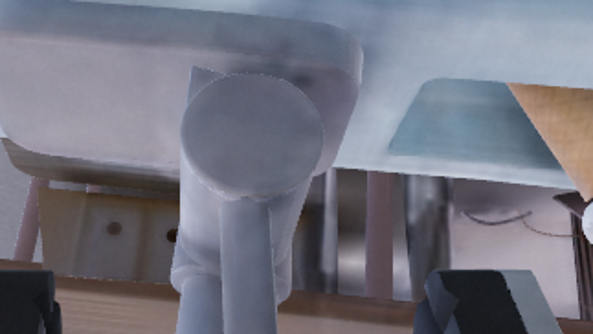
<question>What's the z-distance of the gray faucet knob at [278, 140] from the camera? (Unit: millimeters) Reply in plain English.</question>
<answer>The image puts the gray faucet knob at [278, 140] at a depth of 127mm.</answer>
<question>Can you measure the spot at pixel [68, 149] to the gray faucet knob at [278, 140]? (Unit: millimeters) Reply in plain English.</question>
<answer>Going straight from the spot at pixel [68, 149] to the gray faucet knob at [278, 140] covers 86mm.</answer>
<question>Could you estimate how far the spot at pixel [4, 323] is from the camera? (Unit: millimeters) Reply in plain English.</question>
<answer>From the lens, the spot at pixel [4, 323] is about 98mm away.</answer>
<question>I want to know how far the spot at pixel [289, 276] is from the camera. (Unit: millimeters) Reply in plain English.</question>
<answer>In this image, the depth of the spot at pixel [289, 276] is roughly 163mm.</answer>
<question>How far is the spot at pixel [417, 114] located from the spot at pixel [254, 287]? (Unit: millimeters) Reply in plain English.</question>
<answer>distance from the spot at pixel [417, 114] to the spot at pixel [254, 287] is roughly 113mm</answer>
